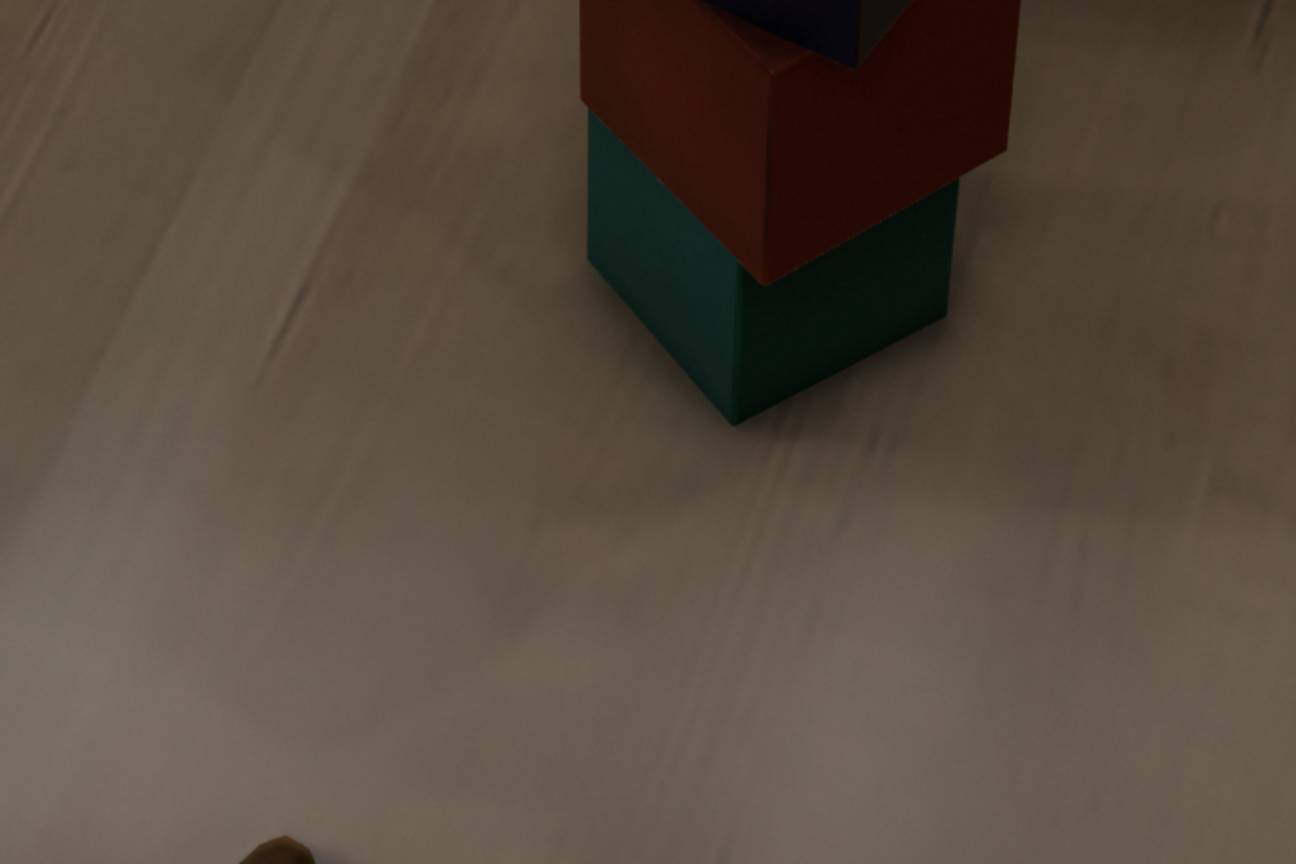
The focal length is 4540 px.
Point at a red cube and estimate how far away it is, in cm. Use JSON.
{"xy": [933, 114], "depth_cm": 71.5}
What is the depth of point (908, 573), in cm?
73.5
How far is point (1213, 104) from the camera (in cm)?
80.2
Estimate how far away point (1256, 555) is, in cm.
73.6
